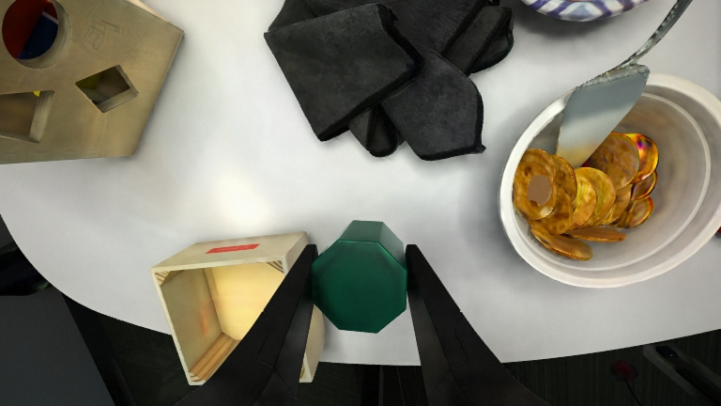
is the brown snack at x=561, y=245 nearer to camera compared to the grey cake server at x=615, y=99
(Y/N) N.
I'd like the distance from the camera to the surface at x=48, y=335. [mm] 1137 millimetres.
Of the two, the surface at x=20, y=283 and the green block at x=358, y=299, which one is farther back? The surface at x=20, y=283.
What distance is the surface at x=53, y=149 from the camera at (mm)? 214 millimetres.
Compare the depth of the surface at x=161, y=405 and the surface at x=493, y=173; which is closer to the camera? The surface at x=493, y=173.
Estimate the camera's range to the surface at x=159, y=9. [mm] 253 millimetres.
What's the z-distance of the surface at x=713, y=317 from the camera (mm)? 266 millimetres.
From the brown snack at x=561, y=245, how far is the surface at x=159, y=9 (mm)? 417 millimetres.
